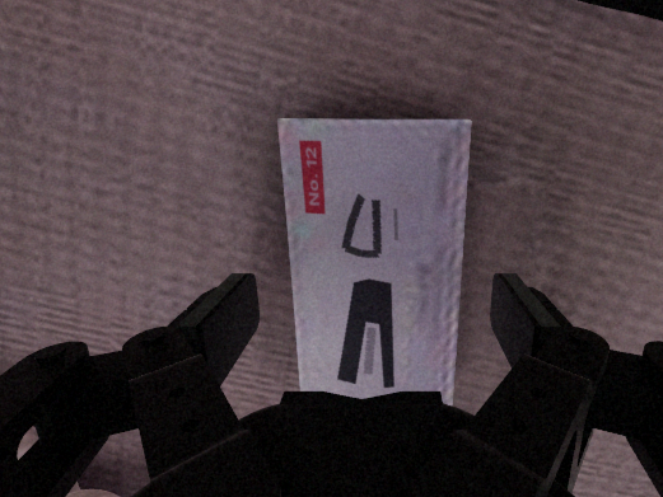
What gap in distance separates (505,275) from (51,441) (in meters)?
0.125

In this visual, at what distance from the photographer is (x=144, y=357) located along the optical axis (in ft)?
0.288

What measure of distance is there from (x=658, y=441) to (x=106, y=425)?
12.3 centimetres

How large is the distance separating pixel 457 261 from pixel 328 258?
0.151 ft

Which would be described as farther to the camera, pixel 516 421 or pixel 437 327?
pixel 437 327

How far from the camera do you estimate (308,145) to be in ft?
0.386

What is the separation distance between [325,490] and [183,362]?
37 millimetres

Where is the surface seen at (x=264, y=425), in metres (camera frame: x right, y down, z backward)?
(-0.011, 0.030, -0.067)

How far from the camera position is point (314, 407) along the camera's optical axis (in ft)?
0.227

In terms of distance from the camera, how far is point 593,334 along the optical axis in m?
0.078

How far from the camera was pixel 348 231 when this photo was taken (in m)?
0.126

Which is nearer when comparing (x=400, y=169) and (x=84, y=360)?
(x=84, y=360)

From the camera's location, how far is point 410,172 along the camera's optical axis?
115 millimetres

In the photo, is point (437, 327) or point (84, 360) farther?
point (437, 327)

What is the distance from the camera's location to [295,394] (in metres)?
0.074

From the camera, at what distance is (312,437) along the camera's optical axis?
0.063 meters

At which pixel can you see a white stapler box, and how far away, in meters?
(364, 284), 0.131 meters

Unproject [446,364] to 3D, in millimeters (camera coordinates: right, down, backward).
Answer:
(46, 45, -138)
